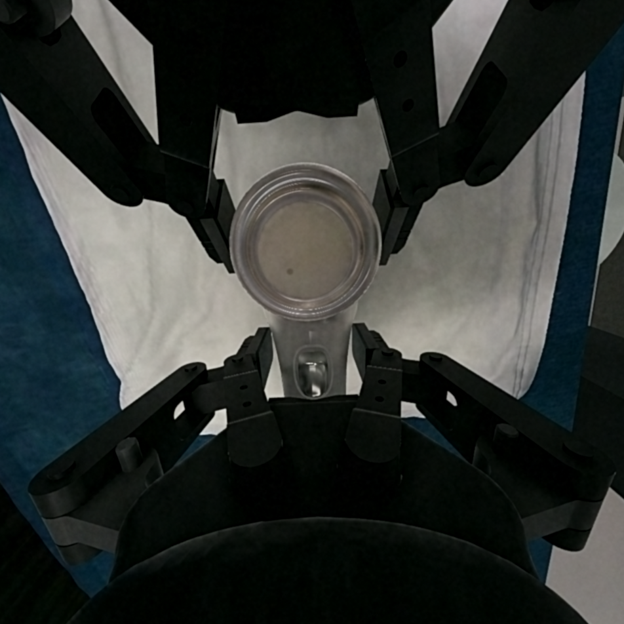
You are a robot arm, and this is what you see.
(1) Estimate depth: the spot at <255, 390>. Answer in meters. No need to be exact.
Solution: about 0.08 m
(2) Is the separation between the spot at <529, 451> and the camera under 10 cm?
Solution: yes
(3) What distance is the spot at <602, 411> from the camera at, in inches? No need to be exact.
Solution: about 14 in
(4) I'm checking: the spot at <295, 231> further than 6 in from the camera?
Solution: no
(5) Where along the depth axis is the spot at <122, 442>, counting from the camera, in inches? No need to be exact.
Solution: about 3 in
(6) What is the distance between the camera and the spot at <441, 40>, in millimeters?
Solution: about 160 mm
